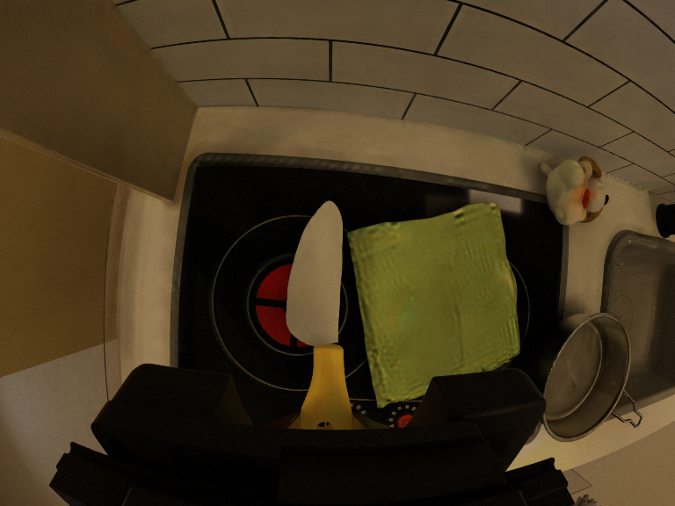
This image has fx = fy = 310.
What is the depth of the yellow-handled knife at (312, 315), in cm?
14.9
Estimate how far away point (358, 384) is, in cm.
18.1
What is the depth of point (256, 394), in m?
0.179
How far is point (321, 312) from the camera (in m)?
0.147
